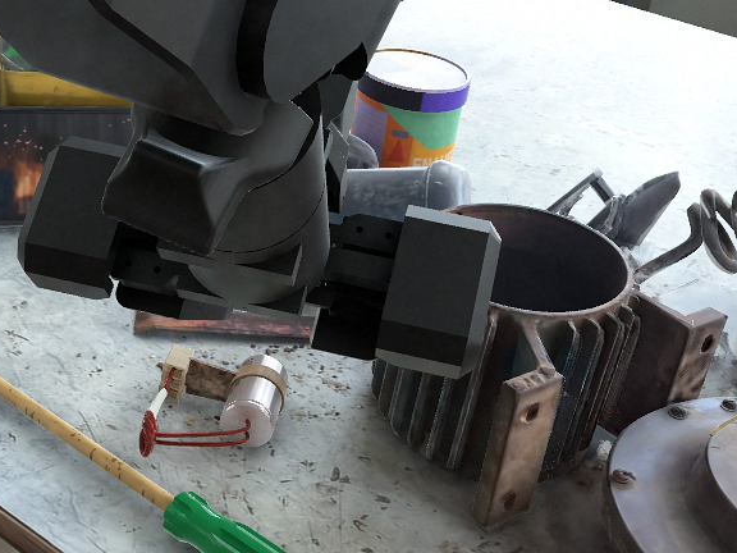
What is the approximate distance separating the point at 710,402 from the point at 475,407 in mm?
130

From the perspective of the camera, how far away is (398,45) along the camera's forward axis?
1.206m

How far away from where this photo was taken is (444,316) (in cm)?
40.9

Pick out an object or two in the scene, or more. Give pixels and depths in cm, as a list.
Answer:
- electrical component (255, 387): 57.6 cm
- green handled screwdriver (205, 536): 49.4 cm

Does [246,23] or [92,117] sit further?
[92,117]

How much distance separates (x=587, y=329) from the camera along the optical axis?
54.1 cm

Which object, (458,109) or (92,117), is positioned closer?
(92,117)

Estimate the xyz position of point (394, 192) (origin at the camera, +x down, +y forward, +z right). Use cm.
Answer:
(-5.5, 71.2, 1.7)

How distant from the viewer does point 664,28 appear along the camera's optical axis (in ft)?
4.651

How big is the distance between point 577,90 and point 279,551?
2.590 feet

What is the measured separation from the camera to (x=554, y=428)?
0.571 meters

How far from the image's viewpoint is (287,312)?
1.329 feet

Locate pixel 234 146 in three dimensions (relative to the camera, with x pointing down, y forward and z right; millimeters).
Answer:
(-37, 305, -38)

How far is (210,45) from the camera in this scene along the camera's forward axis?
0.244 metres

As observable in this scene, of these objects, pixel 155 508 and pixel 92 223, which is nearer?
pixel 92 223

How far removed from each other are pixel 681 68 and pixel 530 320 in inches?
33.14

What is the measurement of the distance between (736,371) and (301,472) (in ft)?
1.039

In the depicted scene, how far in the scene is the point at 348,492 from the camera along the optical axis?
560 mm
